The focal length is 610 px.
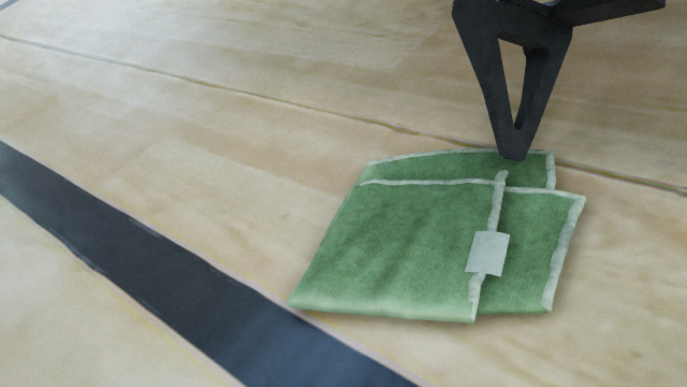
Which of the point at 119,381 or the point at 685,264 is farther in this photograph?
the point at 119,381

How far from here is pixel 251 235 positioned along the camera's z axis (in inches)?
12.94

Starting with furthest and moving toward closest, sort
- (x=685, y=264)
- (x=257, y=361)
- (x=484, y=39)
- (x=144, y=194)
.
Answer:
(x=144, y=194)
(x=484, y=39)
(x=257, y=361)
(x=685, y=264)

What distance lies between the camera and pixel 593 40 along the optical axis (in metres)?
0.37

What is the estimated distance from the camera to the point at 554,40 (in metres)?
0.31

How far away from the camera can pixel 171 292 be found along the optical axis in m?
0.31

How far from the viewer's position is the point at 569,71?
0.35 meters

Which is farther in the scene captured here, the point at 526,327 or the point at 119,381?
the point at 119,381

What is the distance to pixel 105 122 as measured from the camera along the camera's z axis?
50.7 centimetres

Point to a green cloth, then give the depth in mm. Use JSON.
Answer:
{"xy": [436, 231], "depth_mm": 273}

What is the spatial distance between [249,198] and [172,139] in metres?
0.12

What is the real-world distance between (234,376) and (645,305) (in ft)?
0.55

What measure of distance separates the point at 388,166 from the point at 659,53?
16.6cm

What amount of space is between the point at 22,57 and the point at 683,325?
0.76 m

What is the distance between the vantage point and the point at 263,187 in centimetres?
36.0

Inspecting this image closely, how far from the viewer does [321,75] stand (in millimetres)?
448

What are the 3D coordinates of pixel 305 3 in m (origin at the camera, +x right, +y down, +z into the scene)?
(-0.036, -0.179, 0.573)

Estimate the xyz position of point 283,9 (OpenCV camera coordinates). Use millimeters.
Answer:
(-57, -176, 580)
